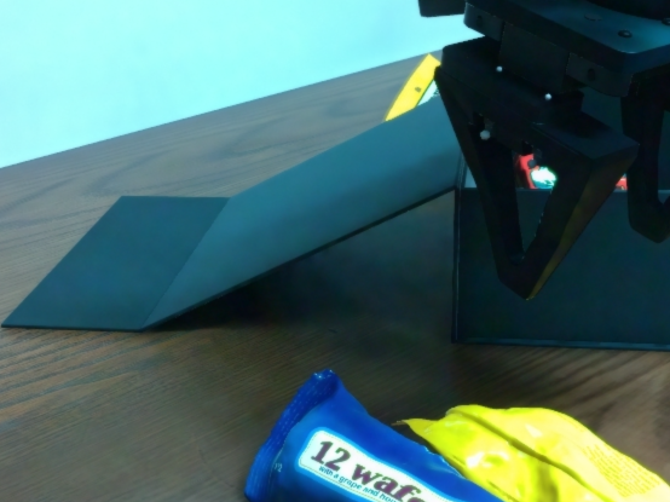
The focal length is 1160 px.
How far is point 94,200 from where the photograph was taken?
31.18 inches

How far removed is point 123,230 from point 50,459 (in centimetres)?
26.1

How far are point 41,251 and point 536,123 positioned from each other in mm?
441

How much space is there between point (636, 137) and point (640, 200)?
0.024 meters

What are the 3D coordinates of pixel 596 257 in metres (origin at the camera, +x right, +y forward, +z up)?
(0.123, 0.546, -0.003)

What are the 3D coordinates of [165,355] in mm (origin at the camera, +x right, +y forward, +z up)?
(-84, 573, -52)

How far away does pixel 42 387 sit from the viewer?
0.547 m

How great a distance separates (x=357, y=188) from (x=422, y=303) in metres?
0.071

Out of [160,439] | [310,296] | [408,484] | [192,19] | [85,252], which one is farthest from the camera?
[192,19]

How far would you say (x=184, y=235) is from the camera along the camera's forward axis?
71.6 cm

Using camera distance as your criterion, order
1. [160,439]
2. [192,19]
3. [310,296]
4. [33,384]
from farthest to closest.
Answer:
[192,19], [310,296], [33,384], [160,439]

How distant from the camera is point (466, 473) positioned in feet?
1.408

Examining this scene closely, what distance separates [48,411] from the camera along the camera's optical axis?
1.723 ft

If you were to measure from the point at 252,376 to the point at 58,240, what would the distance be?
231 millimetres

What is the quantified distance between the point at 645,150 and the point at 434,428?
130 millimetres

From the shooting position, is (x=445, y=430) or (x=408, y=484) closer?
(x=408, y=484)

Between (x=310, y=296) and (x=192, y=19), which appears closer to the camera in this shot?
(x=310, y=296)

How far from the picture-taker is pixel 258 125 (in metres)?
0.947

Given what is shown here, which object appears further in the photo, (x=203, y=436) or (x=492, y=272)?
(x=492, y=272)

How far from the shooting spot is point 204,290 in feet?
1.959

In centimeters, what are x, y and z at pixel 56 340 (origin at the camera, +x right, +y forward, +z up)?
(-14.3, 59.3, -4.6)

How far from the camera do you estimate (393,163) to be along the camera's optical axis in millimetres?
633

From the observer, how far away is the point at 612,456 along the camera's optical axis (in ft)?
1.419
